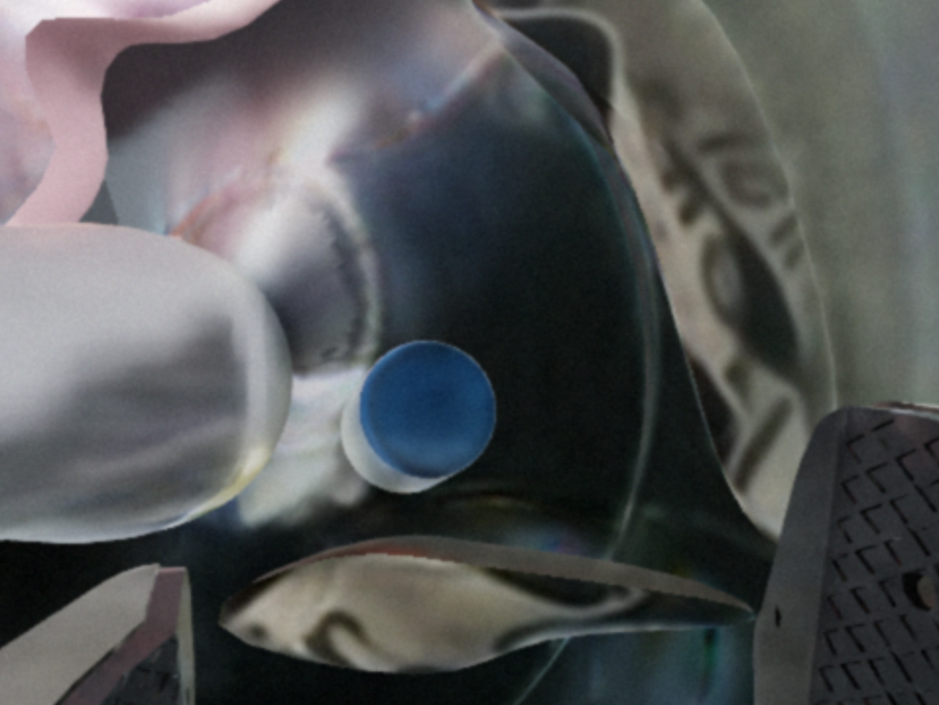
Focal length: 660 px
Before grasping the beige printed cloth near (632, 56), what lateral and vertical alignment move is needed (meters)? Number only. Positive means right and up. 0.042, 0.080
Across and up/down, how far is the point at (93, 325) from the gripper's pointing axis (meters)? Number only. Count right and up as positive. -0.077, 0.021
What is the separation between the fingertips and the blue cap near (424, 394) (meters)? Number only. 0.116
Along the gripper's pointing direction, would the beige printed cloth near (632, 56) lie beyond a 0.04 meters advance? Yes.
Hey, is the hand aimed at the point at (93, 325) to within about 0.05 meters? No.
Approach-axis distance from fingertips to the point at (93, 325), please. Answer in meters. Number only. 0.079
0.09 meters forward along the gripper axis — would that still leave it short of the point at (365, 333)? Yes.
